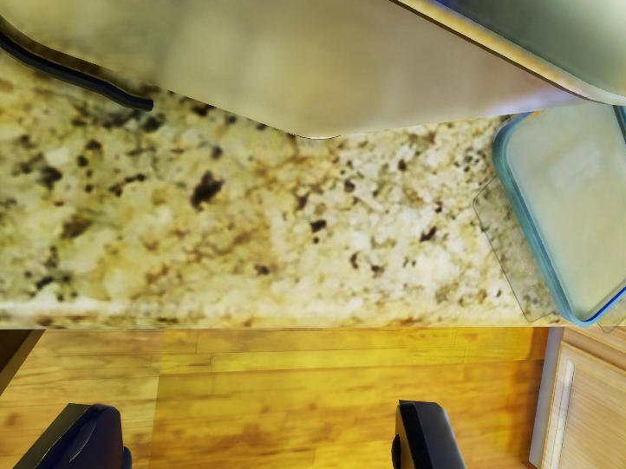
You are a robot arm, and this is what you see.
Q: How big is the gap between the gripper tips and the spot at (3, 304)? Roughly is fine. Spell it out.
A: Nineteen centimetres.
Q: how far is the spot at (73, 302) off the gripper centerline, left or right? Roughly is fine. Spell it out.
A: Eleven centimetres left.
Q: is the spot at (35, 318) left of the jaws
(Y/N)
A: Y.
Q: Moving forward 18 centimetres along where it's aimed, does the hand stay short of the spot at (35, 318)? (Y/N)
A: N.
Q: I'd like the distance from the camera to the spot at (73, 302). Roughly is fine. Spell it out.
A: Twenty-one centimetres.
